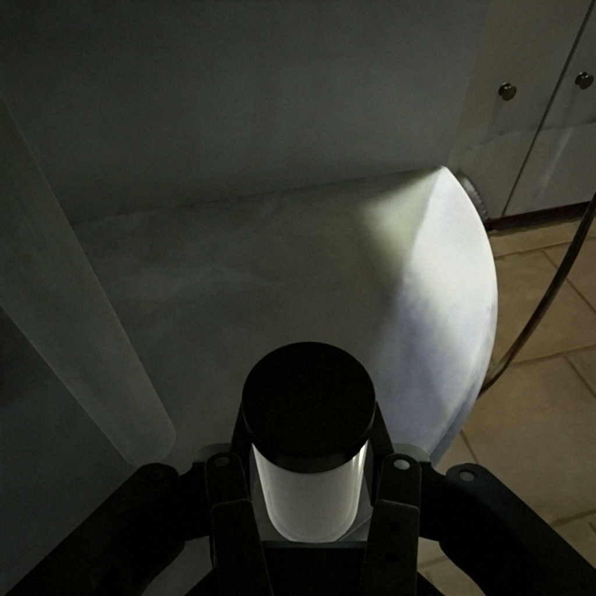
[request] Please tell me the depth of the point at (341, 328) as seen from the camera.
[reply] 11in.
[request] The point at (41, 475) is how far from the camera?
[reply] 9in.
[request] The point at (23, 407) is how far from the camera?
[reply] 10in.
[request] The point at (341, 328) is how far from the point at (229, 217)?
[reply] 6in.
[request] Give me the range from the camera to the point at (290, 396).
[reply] 6in.
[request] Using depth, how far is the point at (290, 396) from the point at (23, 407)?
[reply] 8in.
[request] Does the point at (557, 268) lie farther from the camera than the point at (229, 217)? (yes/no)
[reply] Yes.
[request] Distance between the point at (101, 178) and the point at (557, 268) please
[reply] 46in.
